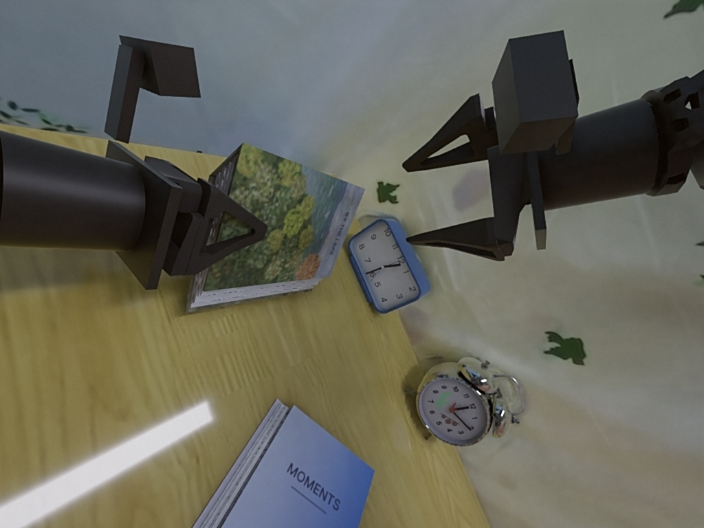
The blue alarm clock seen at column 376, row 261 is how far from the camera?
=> About 47.3 centimetres.
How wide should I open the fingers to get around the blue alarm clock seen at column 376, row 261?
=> About 10.9 centimetres.
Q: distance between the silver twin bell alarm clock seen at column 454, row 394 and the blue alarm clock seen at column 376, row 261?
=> About 23.5 centimetres.
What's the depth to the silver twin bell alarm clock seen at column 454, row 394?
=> About 40.8 centimetres.
